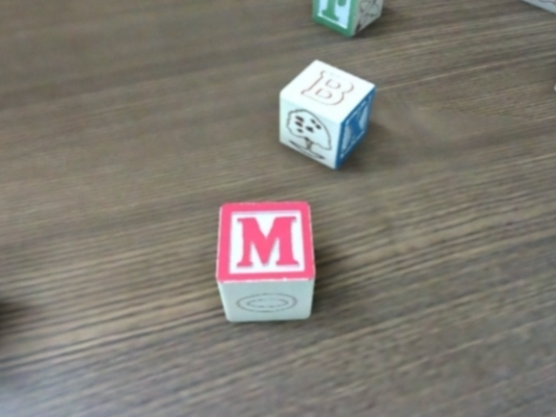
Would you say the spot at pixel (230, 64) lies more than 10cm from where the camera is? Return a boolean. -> true
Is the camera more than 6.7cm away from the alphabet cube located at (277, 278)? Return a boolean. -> true
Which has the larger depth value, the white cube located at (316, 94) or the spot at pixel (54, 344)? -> white cube located at (316, 94)
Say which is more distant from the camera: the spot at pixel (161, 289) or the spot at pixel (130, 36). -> spot at pixel (130, 36)
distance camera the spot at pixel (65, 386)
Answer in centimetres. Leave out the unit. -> 14.4
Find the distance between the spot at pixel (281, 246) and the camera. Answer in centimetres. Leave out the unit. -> 13.9
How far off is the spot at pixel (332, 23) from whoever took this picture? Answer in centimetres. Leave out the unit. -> 26.4
